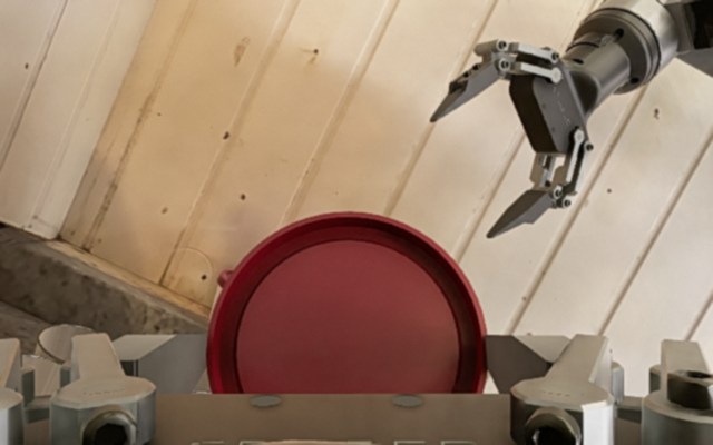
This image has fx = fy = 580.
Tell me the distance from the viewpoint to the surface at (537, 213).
434mm.

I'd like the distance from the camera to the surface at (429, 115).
693mm.

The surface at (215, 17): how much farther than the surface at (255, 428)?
606mm.

